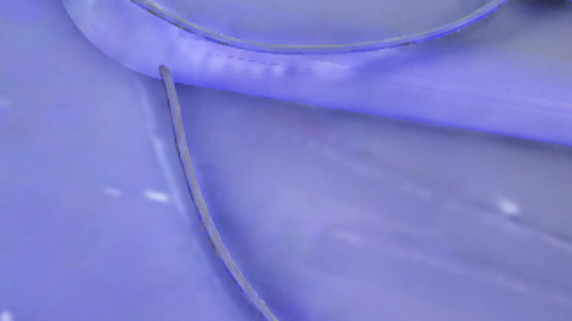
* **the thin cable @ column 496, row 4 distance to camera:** 845 mm
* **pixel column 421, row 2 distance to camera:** 853 mm
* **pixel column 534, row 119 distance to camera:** 849 mm
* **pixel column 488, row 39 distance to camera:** 848 mm
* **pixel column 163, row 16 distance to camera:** 850 mm
